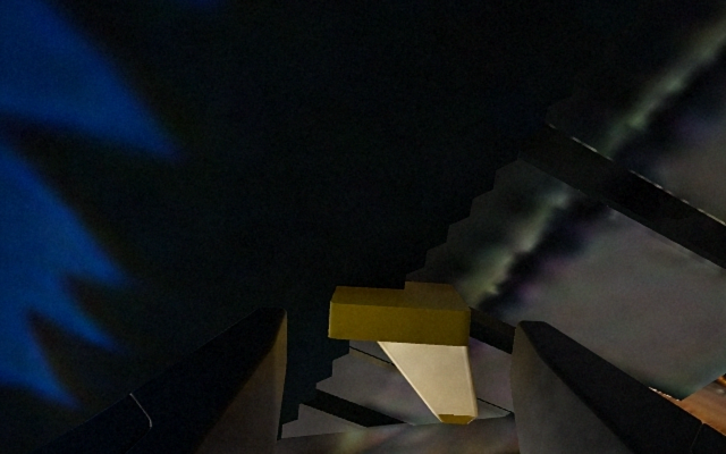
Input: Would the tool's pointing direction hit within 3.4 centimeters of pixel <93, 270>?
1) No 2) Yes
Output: 1
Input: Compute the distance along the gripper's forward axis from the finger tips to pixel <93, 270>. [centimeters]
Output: 1.6 centimeters.
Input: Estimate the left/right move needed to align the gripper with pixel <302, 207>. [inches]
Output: Left: 0.6 inches.
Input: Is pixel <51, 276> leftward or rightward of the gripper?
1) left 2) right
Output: 1
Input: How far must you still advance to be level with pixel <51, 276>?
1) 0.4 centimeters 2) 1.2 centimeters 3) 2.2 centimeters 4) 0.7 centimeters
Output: 3
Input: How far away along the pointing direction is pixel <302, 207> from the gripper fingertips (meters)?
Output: 0.008 meters.
